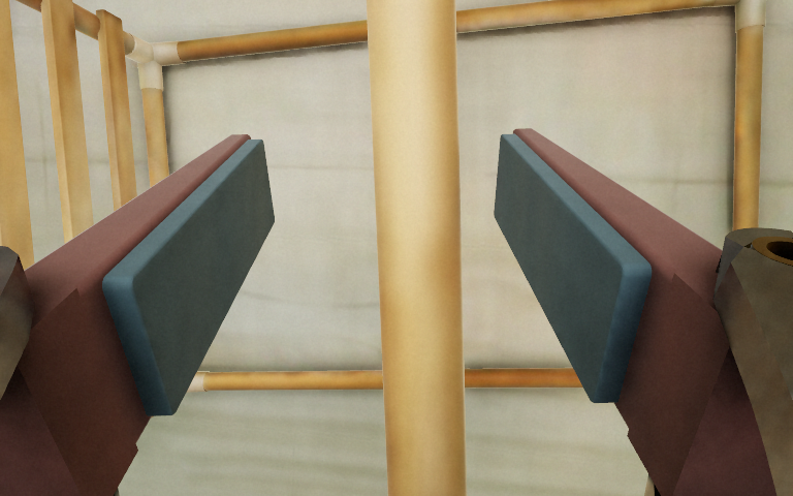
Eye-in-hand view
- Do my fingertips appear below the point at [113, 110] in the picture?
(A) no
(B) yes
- (B)
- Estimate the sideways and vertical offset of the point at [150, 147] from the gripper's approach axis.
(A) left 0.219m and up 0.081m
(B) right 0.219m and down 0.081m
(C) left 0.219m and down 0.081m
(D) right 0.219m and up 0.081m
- (C)
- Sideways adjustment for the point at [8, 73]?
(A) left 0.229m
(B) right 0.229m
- (A)
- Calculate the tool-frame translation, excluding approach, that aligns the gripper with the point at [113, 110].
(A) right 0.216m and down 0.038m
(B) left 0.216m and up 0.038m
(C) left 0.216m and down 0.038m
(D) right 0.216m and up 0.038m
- (C)
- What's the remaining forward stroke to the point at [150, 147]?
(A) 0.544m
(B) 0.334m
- (B)
